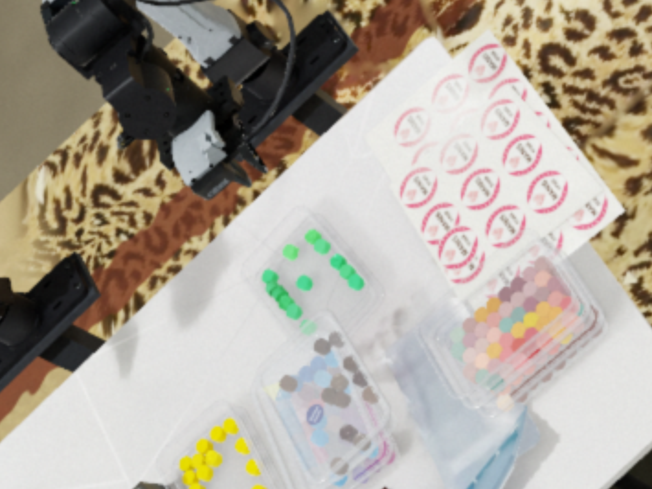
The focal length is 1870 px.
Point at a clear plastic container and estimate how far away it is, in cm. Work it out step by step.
Location: (529, 304)
Opposite edges: (435, 368), (558, 264)
Span in pixels = √((558 - 435)² + (368 - 264)²) = 161 px
True span ≈ 16.9 cm
Depth = focal length · true span / span in pixels = 1870 · 16.9 / 161 = 196.3 cm
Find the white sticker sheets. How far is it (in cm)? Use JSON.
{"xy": [474, 87], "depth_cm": 223.7}
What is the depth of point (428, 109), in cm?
225.8
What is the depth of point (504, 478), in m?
1.928
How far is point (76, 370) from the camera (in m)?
2.482
